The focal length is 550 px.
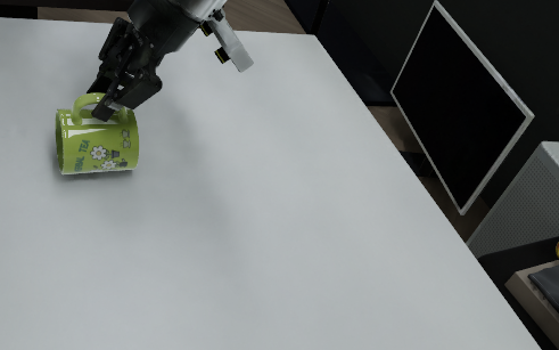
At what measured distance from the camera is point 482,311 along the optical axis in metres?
0.749

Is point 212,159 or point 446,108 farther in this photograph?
point 446,108

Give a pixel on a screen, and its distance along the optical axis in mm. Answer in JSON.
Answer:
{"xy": [477, 119], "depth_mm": 1842}

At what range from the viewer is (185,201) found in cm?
75.5

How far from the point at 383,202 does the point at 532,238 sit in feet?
3.200

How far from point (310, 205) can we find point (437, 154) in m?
1.333

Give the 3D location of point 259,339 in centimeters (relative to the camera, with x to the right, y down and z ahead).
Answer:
(-2.4, 18.8, 62.5)

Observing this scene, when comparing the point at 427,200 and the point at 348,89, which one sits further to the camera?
the point at 348,89

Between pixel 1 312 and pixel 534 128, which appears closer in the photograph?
pixel 1 312

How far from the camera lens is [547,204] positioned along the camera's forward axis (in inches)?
62.78

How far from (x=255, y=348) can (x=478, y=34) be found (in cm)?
196.7

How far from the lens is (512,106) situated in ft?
5.560

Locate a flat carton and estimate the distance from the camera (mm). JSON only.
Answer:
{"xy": [540, 314], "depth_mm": 1128}

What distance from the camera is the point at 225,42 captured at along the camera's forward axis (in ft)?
2.146

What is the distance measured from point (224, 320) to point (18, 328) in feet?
0.721

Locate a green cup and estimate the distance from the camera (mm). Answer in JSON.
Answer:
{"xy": [81, 151], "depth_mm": 688}

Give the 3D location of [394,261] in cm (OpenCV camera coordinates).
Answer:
(16.1, 12.1, 77.6)

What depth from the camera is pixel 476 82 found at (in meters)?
1.862

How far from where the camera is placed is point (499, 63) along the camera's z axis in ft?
7.049

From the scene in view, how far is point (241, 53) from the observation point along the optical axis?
65.8 centimetres
